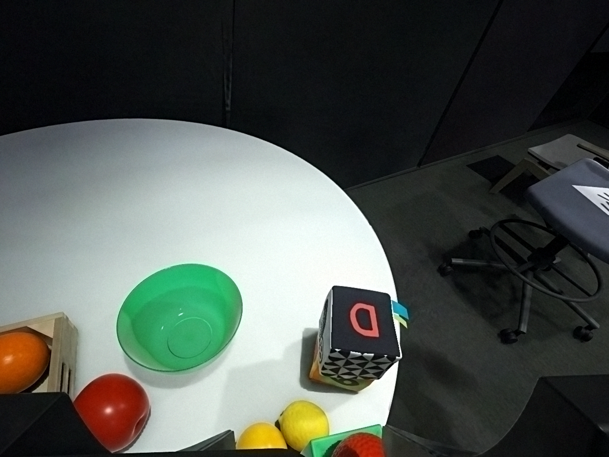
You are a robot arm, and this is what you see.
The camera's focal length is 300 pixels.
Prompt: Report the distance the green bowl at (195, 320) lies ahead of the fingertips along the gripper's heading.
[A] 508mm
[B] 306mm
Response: B

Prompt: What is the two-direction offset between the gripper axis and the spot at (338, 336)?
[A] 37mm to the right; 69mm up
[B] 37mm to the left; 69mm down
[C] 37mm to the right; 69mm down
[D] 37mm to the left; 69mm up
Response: C

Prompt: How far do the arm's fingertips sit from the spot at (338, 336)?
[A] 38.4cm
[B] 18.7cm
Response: B

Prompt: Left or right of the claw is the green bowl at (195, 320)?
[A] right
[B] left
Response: B

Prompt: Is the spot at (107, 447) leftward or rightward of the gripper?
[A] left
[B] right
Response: A

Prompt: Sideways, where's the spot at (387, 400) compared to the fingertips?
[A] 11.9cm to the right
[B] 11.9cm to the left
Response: A

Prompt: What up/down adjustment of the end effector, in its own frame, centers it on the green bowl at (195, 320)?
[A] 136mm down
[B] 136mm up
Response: A

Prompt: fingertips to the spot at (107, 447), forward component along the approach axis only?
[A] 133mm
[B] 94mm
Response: A

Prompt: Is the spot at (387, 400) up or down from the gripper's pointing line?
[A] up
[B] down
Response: B

